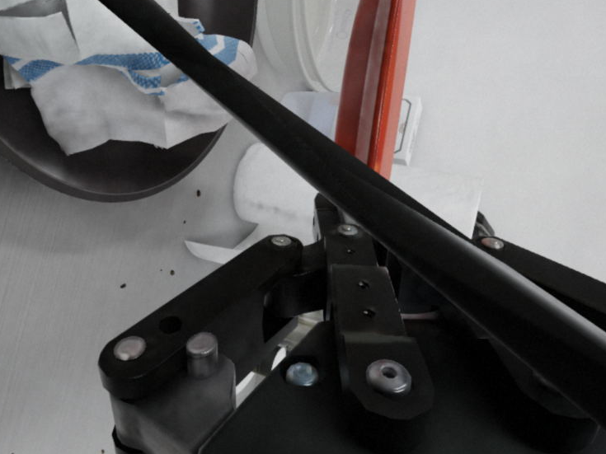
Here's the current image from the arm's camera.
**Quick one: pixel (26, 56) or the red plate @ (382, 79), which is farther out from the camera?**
Pixel (26, 56)

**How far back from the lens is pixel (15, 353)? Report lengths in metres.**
0.330 m

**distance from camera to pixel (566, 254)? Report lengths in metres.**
0.686 m

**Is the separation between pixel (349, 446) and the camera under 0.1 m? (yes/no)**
Yes

